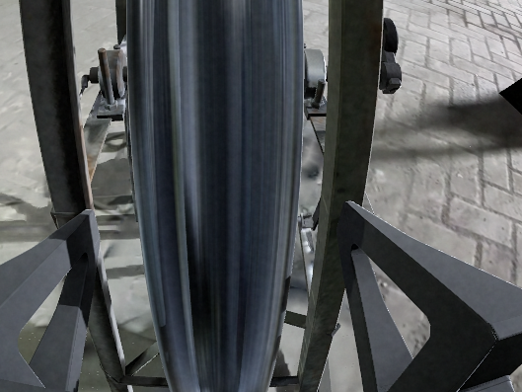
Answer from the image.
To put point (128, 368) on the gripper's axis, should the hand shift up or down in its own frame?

down

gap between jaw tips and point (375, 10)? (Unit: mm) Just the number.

153

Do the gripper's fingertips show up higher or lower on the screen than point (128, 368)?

higher

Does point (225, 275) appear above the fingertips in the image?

no

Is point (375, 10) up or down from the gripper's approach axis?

up

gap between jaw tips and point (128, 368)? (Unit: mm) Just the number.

440

